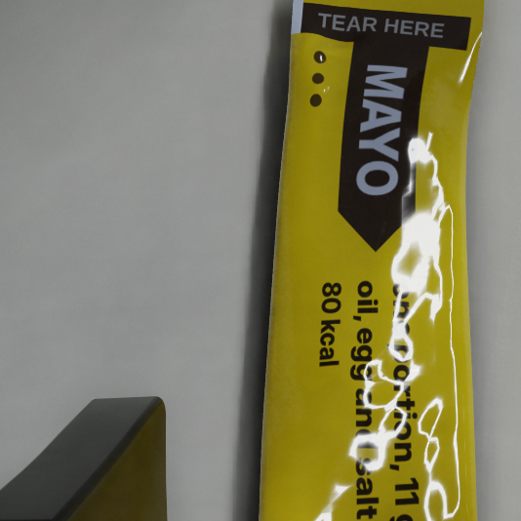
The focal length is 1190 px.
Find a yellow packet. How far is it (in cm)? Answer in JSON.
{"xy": [374, 514], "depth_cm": 14.9}
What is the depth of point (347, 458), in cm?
15.0
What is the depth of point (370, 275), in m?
0.161
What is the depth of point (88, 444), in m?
0.102
